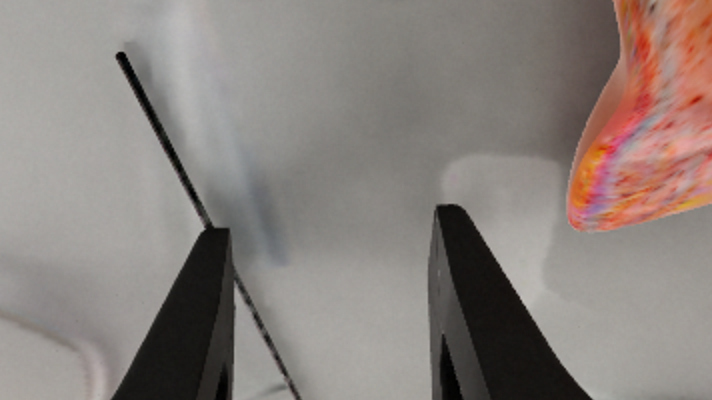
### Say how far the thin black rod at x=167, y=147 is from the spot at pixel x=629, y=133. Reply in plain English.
Straight-line distance, the thin black rod at x=167, y=147 to the spot at pixel x=629, y=133: 4.9 cm.

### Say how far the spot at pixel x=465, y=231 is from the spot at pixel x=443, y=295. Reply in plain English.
Straight-line distance, the spot at pixel x=465, y=231 to the spot at pixel x=443, y=295: 0.7 cm.

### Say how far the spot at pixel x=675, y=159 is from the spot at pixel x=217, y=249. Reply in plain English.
Straight-line distance, the spot at pixel x=675, y=159 to the spot at pixel x=217, y=249: 5.1 cm.

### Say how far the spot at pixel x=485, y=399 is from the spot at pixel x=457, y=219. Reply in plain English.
Straight-line distance, the spot at pixel x=485, y=399 to the spot at pixel x=457, y=219: 3.0 cm.

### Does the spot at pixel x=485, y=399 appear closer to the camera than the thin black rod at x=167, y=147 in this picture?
yep

